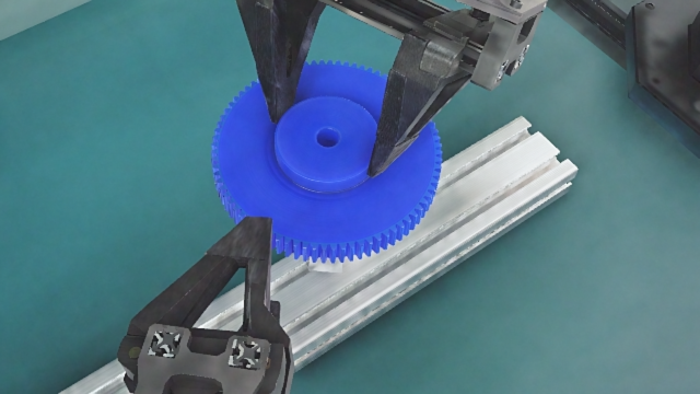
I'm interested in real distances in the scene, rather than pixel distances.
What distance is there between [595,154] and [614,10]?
0.151 meters

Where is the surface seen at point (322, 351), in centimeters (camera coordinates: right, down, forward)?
(-1.8, 10.0, 55.9)

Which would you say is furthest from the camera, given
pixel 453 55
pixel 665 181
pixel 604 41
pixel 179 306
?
pixel 604 41

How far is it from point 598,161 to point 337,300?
24.1 centimetres

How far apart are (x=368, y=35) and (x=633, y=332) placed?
1.055 feet

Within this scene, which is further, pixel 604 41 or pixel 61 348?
pixel 604 41

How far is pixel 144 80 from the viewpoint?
69.1 cm

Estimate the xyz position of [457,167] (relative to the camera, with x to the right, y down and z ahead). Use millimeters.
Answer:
(77, -21, 617)

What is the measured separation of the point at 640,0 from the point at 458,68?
0.449 metres

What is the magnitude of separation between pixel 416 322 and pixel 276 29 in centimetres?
24.6

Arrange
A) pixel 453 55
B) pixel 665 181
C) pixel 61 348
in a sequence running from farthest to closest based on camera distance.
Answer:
1. pixel 665 181
2. pixel 61 348
3. pixel 453 55

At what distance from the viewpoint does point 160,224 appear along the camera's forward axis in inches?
24.22

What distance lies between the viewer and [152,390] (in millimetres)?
297

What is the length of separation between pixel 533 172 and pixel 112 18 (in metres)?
0.372

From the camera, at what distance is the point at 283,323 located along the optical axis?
1.780 ft

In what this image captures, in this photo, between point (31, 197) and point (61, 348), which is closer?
point (61, 348)

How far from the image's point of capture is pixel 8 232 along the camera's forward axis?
1.990 ft

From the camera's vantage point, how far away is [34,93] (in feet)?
2.226

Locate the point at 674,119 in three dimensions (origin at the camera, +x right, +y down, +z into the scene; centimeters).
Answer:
(24.0, -5.7, 64.3)

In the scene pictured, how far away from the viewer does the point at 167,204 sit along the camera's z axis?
625 millimetres

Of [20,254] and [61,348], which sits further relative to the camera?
[20,254]

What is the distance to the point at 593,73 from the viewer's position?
71.5cm

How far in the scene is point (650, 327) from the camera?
0.585 metres
